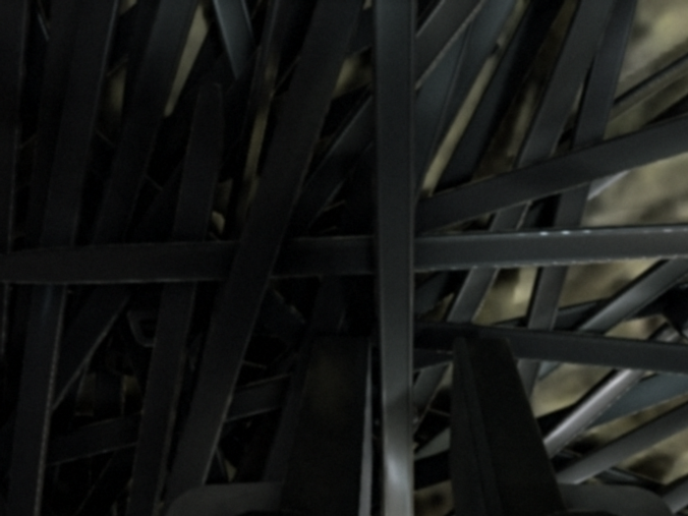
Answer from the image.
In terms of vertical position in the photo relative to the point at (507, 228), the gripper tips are further down.
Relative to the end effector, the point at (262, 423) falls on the left.
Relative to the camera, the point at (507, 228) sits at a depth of 100mm.
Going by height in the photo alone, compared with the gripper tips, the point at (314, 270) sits higher.
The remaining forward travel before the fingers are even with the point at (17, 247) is 20mm.
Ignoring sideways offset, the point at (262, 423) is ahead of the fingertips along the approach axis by 11mm.
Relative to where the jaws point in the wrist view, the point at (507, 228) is 22mm up.
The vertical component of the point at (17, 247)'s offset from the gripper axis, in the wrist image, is 16mm up.
